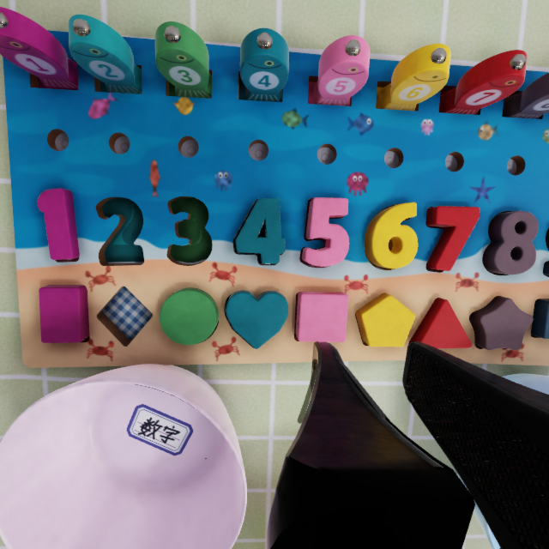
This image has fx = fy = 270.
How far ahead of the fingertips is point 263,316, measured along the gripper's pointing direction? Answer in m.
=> 0.051 metres
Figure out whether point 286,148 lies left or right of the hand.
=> left
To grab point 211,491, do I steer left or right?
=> left
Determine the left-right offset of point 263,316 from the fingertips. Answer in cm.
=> left by 4.1 centimetres
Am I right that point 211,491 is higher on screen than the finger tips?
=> no
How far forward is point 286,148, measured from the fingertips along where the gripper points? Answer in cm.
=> 7.2 centimetres
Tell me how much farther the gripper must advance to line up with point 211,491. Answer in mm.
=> 34 millimetres
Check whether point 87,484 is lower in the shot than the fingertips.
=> yes
